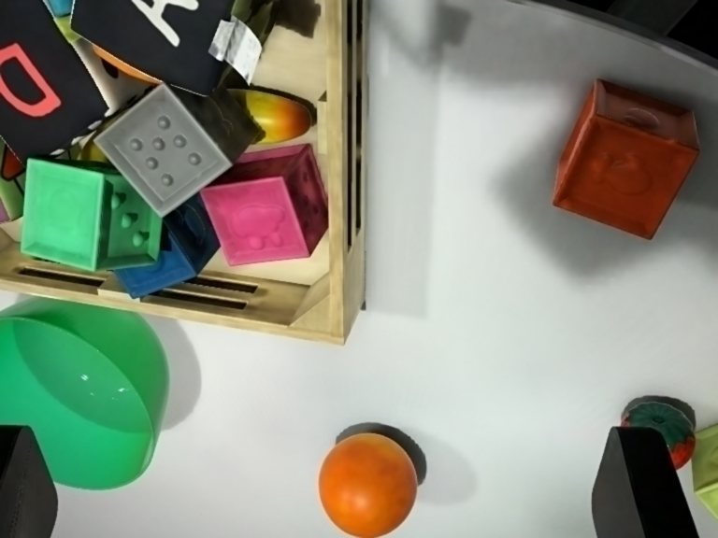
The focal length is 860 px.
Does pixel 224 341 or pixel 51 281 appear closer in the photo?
pixel 51 281

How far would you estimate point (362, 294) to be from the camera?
0.56 meters

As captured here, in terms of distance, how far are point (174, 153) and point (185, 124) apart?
1.8cm

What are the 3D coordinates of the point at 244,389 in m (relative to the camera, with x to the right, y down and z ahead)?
(-0.086, 0.091, 0.644)

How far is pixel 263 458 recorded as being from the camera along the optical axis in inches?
26.71

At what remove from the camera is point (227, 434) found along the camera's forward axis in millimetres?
675

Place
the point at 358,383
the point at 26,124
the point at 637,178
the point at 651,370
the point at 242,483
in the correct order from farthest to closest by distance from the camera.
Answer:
the point at 242,483 → the point at 358,383 → the point at 651,370 → the point at 26,124 → the point at 637,178

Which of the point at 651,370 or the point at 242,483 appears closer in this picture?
the point at 651,370

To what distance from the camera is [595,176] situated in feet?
1.41

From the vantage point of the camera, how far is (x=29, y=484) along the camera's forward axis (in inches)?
4.96

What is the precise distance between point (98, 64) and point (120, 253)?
4.04 inches

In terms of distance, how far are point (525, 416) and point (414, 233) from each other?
15.6cm

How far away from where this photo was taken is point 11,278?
22.62 inches

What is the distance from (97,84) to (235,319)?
170 millimetres

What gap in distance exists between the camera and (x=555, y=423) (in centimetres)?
58.5

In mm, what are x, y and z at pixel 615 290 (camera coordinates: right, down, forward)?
(156, 13, 519)

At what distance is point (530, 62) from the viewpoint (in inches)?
18.10
